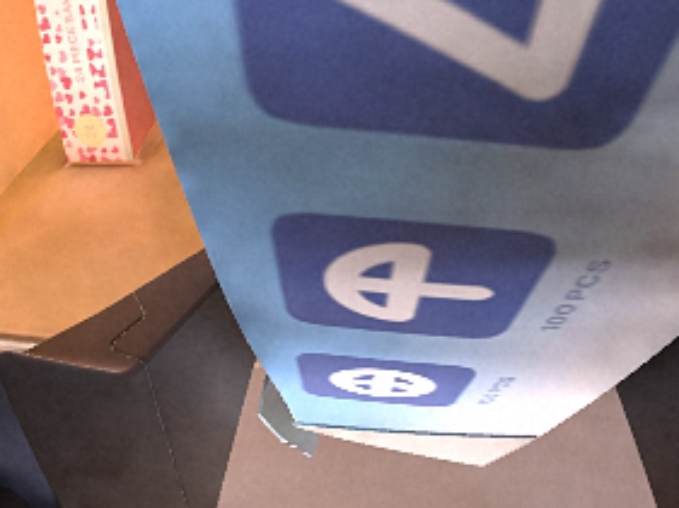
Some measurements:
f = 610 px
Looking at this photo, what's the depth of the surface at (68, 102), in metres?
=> 0.425 m
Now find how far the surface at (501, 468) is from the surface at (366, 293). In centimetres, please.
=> 22.6 cm
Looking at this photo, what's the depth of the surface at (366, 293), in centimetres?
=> 6.8 cm
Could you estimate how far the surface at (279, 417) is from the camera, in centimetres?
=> 15.3 cm
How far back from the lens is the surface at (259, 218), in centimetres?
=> 5.6 cm
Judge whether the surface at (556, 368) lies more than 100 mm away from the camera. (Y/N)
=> N
